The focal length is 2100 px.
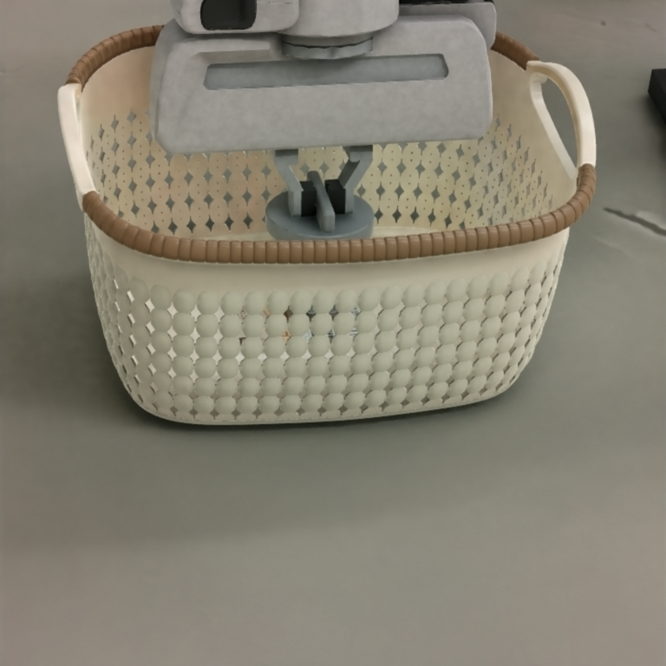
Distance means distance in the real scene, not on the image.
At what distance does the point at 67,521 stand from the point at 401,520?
185 mm

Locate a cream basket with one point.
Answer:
[415,347]

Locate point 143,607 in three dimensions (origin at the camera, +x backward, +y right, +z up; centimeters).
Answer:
(-110.3, -10.0, -14.4)

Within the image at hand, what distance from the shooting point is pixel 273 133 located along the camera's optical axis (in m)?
1.216

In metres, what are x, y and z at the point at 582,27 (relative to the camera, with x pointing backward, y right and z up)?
(-1.605, 0.191, 0.234)

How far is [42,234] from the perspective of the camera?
135.2 centimetres

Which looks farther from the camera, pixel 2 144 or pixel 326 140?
pixel 2 144

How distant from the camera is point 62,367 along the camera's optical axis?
1.251 meters

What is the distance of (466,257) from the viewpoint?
114.3 cm

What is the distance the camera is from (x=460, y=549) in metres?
1.153

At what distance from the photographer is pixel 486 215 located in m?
1.343

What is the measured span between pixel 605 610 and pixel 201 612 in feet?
0.709

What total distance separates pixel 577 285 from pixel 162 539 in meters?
0.353

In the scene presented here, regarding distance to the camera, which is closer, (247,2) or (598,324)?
(247,2)

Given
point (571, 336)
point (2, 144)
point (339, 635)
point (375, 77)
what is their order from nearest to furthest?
point (339, 635) → point (375, 77) → point (571, 336) → point (2, 144)

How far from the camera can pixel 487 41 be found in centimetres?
123.2

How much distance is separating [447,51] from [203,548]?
32.1cm

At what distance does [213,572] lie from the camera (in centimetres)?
112.6
